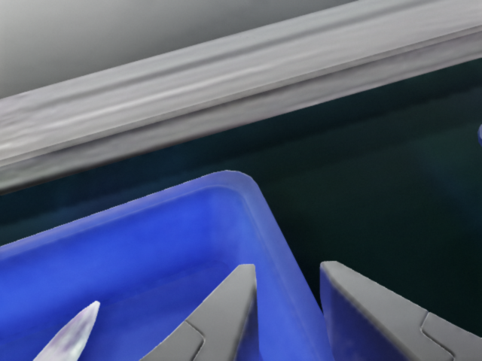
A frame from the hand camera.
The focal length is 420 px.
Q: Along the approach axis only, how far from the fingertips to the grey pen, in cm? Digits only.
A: 2.3
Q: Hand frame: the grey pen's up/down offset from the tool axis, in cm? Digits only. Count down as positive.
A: +3.9
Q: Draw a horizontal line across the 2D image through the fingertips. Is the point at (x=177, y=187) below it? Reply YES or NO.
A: NO
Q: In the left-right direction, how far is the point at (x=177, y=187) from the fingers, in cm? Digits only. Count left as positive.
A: +3.6
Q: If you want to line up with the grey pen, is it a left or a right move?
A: left
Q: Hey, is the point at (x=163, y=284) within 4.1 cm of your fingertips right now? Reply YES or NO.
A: NO
